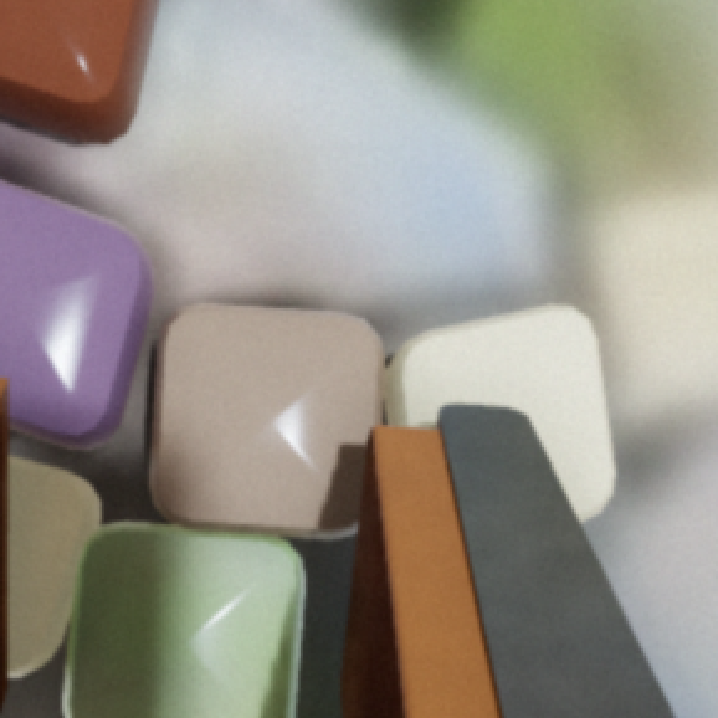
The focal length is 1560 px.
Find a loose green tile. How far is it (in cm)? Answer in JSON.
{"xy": [180, 662], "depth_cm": 7.3}
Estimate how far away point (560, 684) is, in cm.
5.0
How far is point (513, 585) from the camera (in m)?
0.056
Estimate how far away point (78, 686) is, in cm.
7.4
